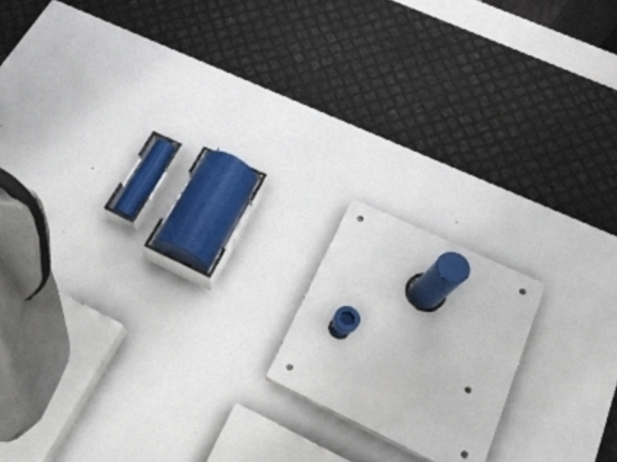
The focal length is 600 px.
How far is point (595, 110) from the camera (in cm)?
36.6
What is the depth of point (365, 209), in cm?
32.4
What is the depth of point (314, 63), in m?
0.377
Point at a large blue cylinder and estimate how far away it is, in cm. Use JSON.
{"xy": [210, 217], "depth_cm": 29.9}
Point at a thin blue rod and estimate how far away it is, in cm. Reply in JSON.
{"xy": [140, 187], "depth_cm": 32.4}
